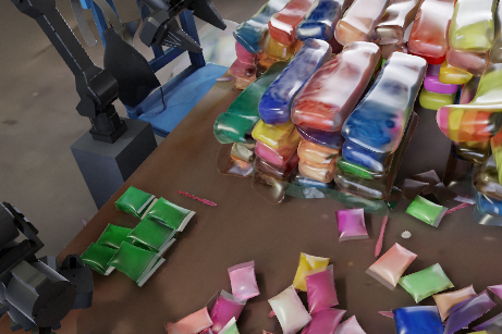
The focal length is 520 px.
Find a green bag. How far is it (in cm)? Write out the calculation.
Pixel: (166, 207)
Endpoints: (154, 204), (187, 221)
Apparent size = √((187 - 154)² + (221 - 204)²) = 37 px
True size ≈ 7.1 cm
Depth = focal length × true size / apparent size = 520 × 7.1 / 37 = 99.8 cm
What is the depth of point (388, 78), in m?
0.945
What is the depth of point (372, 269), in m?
0.842
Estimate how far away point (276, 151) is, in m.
0.955
